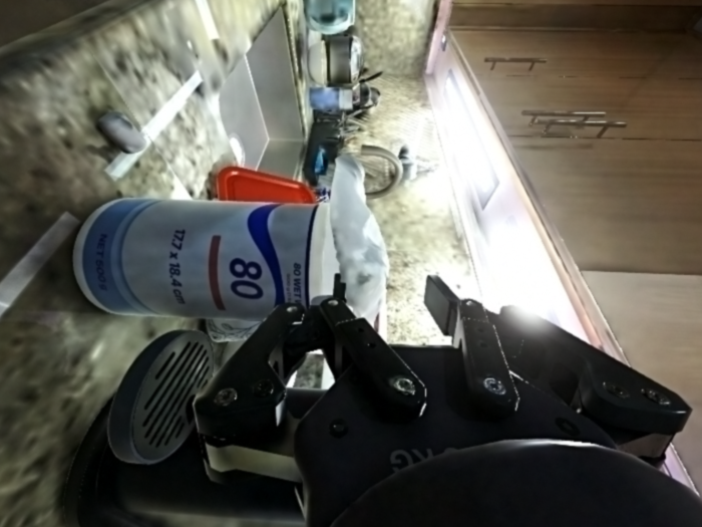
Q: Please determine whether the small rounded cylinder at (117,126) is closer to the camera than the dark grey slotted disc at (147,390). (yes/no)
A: No
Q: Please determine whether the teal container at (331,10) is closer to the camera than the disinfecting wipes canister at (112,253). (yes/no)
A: No
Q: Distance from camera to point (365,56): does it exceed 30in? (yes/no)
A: Yes
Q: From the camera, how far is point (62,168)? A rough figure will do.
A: Roughly 0.18m
